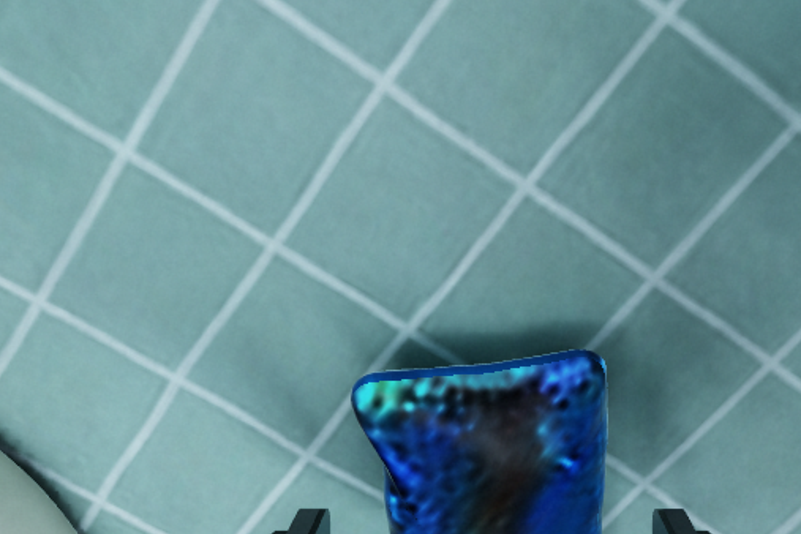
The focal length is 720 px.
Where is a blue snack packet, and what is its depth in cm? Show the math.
Location: (446, 444)
Edges: (383, 471), (604, 471)
Apparent span = 604 - 383 = 221 px
True span ≈ 5.4 cm
Distance from the camera = focal length × true span / apparent span = 720 × 5.4 / 221 = 17.6 cm
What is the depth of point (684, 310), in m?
0.18
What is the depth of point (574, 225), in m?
0.17
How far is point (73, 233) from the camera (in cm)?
17.1
